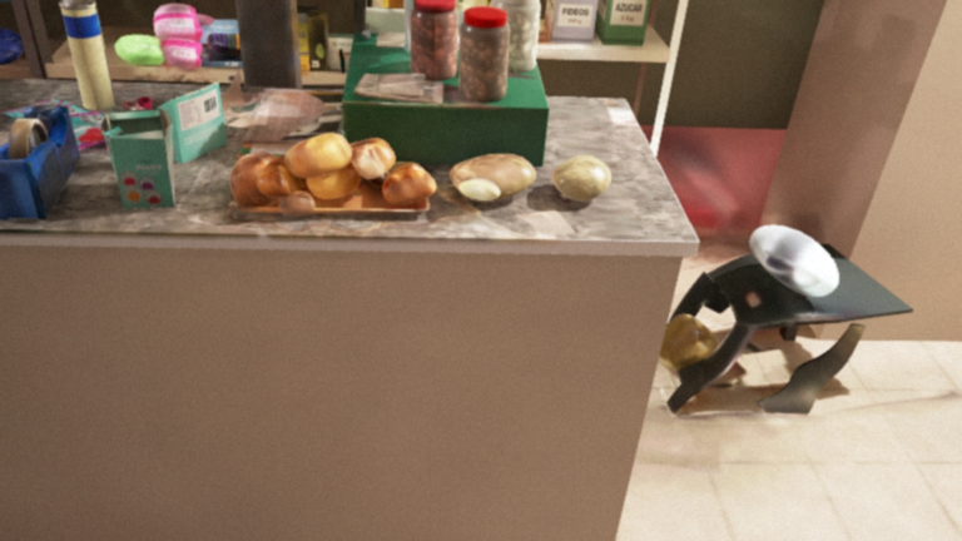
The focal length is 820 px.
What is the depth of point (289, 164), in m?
1.32
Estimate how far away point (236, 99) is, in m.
1.67
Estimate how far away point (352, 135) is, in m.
1.45
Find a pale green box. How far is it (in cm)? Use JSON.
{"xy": [140, 154], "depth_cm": 126.8}
